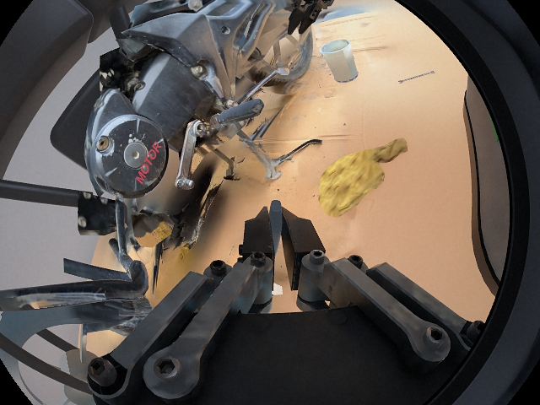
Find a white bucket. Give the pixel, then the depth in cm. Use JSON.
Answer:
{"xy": [343, 68], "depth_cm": 64.9}

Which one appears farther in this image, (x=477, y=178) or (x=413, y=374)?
(x=477, y=178)

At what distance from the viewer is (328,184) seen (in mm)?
535

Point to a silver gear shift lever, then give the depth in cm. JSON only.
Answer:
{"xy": [185, 168], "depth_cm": 35.7}

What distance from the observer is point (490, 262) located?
7.96 inches

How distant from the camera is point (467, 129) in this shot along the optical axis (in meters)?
0.325

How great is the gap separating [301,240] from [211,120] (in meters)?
0.380

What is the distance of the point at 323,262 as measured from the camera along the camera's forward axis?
6.9 cm

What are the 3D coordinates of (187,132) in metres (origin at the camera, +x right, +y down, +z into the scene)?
(-0.154, -0.132, 0.367)

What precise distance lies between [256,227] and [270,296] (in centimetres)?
3.2

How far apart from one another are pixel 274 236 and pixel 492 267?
0.373 metres

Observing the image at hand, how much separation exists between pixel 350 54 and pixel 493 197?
669 millimetres

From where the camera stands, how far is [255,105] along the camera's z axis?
31.8cm

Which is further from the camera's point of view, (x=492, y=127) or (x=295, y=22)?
(x=295, y=22)

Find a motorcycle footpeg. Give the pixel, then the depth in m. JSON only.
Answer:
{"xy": [256, 105], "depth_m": 0.318}

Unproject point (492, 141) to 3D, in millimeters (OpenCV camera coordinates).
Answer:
(346, -95, 195)

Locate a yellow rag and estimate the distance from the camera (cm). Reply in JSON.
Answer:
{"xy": [333, 197], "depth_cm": 50.2}

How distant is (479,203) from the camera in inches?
9.88

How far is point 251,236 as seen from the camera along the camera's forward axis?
3.42 inches

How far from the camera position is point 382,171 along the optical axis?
18.88 inches

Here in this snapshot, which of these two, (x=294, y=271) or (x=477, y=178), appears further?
(x=477, y=178)
